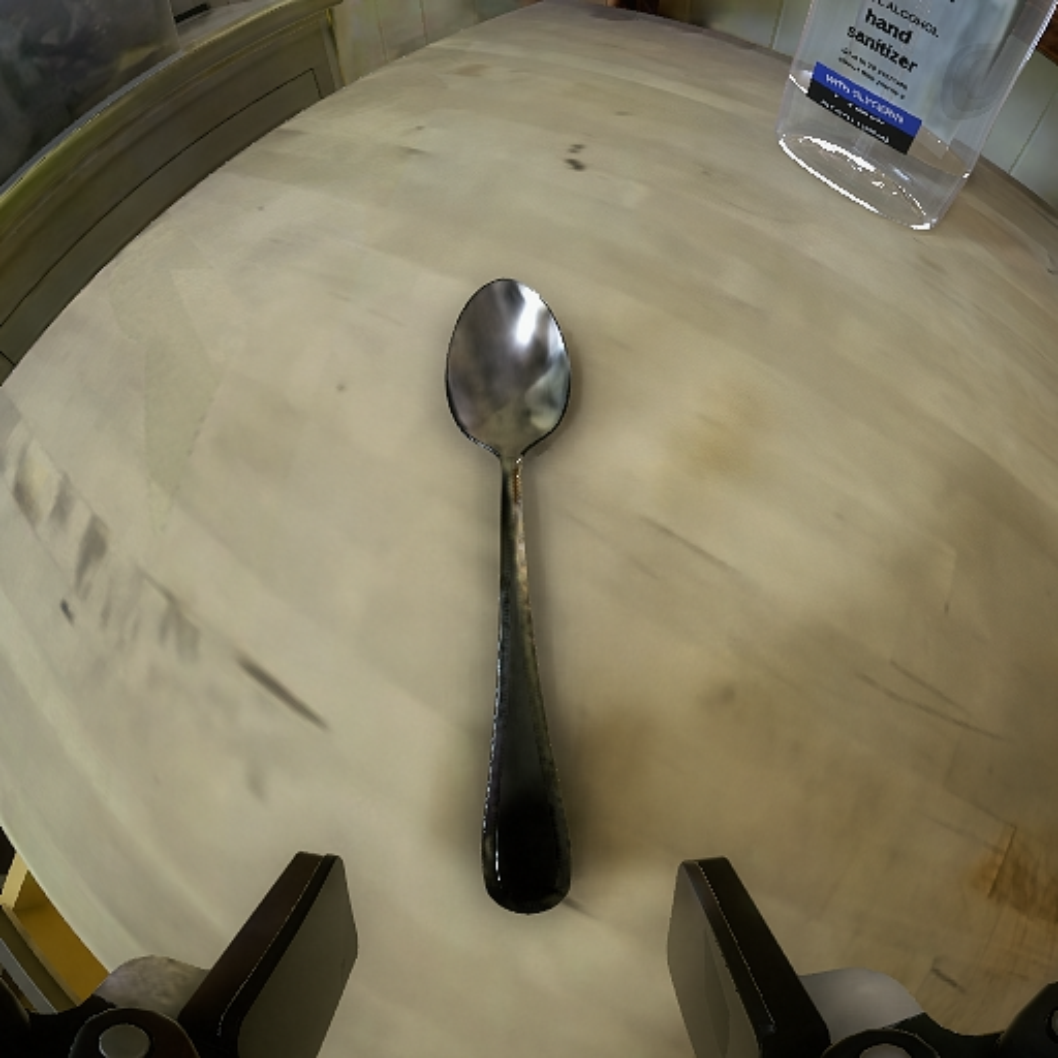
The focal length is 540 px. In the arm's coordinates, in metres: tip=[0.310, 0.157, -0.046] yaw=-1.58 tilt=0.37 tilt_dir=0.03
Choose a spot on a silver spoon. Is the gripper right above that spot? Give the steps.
Silver spoon: at (521, 393)
Going straight down, the gripper lands at: (518, 855)
Error right in the image ≈ 0.001 m
Error up in the image ≈ 0.119 m
Image right, in the arm's axes = (cos(yaw), sin(yaw)) = (cos(-1.58), sin(-1.58)) = (-0.009, -1.000)
Image up, in the arm's axes = (-sin(yaw), cos(yaw)) = (1.000, -0.009)
Move = error right × image right + error up × image up = 0.001 × (-0.009, -1.000) + 0.119 × (1.000, -0.009) = (0.119, -0.002) m
Target = tip + move = (0.310, 0.157) + (0.119, -0.002) = (0.429, 0.155) m
Distance to move = √(0.119² + (-0.002)²) = 0.119 m
Lined up (within 0.02 m)? 0.119 ≥ 0.02, so no
